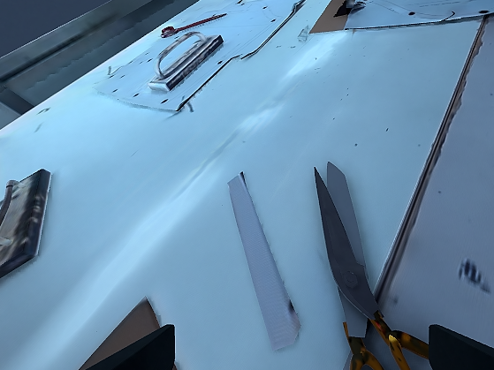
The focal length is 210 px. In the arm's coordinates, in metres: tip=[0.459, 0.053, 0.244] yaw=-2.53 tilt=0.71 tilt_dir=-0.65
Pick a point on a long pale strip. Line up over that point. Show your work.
Long pale strip: at (254, 241)
Going straight down, the gripper lands at: (330, 330)
Offset right in the image: about -0.080 m
Offset up in the image: about 0.086 m
Image right, in the arm's axes = (cos(yaw), sin(yaw)) = (cos(-2.53), sin(-2.53)) = (-0.819, -0.574)
Image up, in the arm's axes = (-sin(yaw), cos(yaw)) = (0.574, -0.819)
Move = offset right * image right + offset up * image up = -0.080 * (-0.819, -0.574) + 0.086 * (0.574, -0.819) = (0.115, -0.025) m
Goal = tip + move = (0.459, 0.053) + (0.115, -0.025) = (0.574, 0.028) m
Distance to move = sqrt(0.115^2 + (-0.025)^2) = 0.118 m
Lined up before the move (within 0.02 m)? 0.118 >= 0.02, so no
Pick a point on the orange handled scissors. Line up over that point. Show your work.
Orange handled scissors: at (334, 222)
Going straight down, the gripper lands at: (330, 330)
Offset right in the image: about 0.019 m
Offset up in the image: about 0.095 m
Image right, in the arm's axes = (cos(yaw), sin(yaw)) = (cos(-2.53), sin(-2.53)) = (-0.819, -0.574)
Image up, in the arm's axes = (-sin(yaw), cos(yaw)) = (0.574, -0.819)
Move = offset right * image right + offset up * image up = 0.019 * (-0.819, -0.574) + 0.095 * (0.574, -0.819) = (0.039, -0.089) m
Goal = tip + move = (0.459, 0.053) + (0.039, -0.089) = (0.498, -0.036) m
Distance to move = sqrt(0.039^2 + (-0.089)^2) = 0.097 m
Lined up before the move (within 0.02 m)? 0.097 >= 0.02, so no
